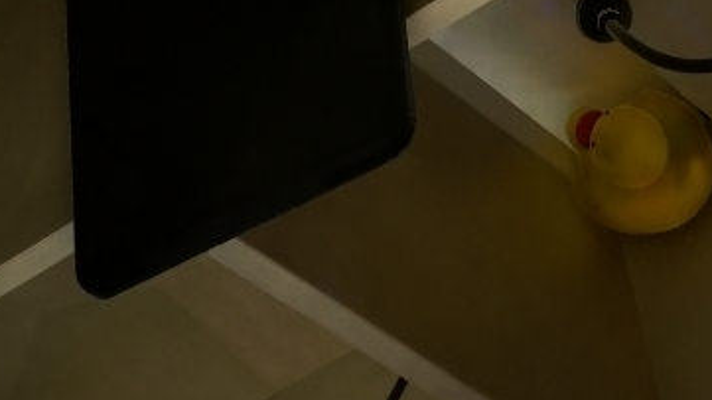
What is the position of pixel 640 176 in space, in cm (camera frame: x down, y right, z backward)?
(-1.3, 16.0, -170.7)

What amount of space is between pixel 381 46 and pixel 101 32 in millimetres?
170

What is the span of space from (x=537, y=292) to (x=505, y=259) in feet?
0.095

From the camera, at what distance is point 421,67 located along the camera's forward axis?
1.650m

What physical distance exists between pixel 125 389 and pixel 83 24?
0.523 metres

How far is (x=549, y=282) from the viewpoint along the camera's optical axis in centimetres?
165.5

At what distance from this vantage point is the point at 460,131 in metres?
1.653

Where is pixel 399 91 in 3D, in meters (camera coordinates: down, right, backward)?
(-0.044, 0.018, -1.241)

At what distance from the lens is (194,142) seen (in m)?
1.299

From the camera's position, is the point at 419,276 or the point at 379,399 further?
the point at 379,399

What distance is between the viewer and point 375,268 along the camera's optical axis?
1.483m

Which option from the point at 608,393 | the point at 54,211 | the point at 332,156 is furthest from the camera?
the point at 608,393

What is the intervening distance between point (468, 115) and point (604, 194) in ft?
0.384

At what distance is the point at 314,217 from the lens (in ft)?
4.772

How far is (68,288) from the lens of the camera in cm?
177.1

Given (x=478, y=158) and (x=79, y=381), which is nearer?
(x=478, y=158)

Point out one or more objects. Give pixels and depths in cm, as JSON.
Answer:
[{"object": "yellow rubber duck", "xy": [647, 188], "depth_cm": 172.6}]

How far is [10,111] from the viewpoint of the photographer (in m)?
1.404
